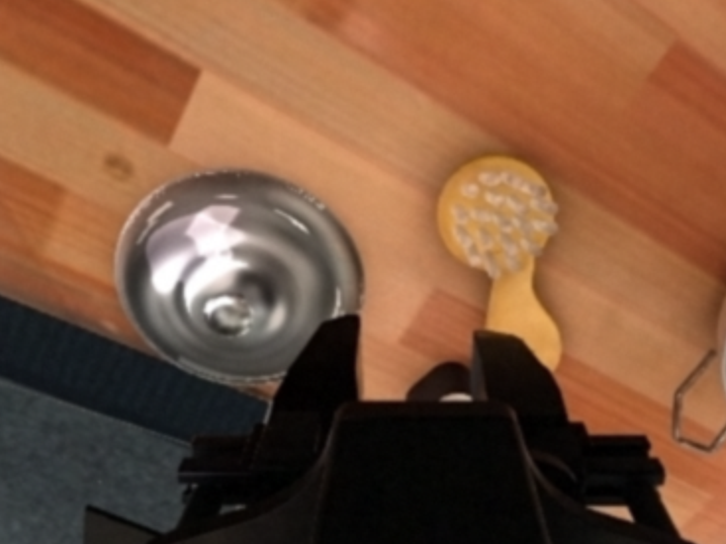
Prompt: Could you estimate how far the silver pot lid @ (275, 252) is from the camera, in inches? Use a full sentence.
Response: The silver pot lid @ (275, 252) appears at a camera distance of 7.2 inches.

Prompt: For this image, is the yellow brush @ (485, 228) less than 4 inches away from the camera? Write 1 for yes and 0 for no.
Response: 0

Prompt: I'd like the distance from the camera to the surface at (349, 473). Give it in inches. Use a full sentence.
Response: In camera coordinates, the surface at (349, 473) has a depth of 2.8 inches.

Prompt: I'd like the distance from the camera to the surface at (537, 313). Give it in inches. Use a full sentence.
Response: Along the camera's viewing axis, the surface at (537, 313) is 7.7 inches out.

